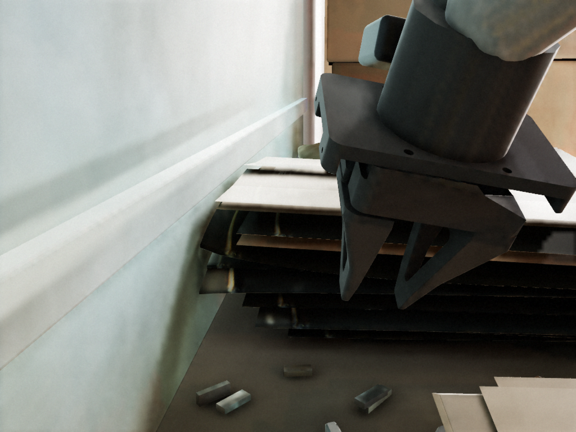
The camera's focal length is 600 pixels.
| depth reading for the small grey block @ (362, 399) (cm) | 41 |
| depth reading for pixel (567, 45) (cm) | 186 |
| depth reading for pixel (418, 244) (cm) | 30 |
